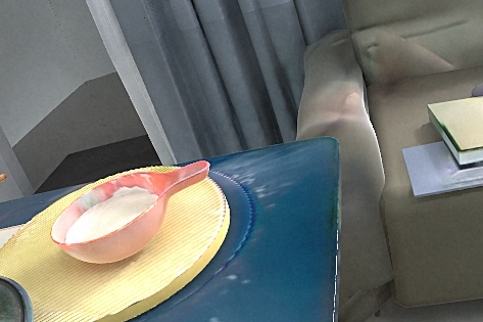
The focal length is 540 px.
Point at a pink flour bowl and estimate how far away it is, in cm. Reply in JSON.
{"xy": [123, 216], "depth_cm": 73.0}
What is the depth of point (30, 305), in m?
0.55
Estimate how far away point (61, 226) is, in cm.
75.6
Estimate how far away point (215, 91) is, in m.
2.24
